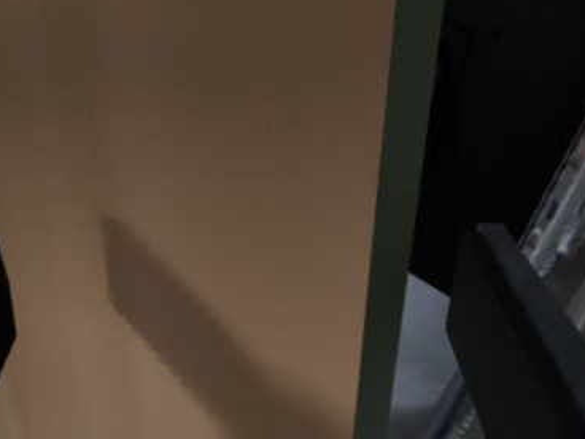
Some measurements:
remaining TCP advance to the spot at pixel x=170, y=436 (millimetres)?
10 millimetres
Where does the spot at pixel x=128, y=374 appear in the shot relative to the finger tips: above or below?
below
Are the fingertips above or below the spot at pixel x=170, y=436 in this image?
above
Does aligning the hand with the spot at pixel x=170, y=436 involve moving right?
no
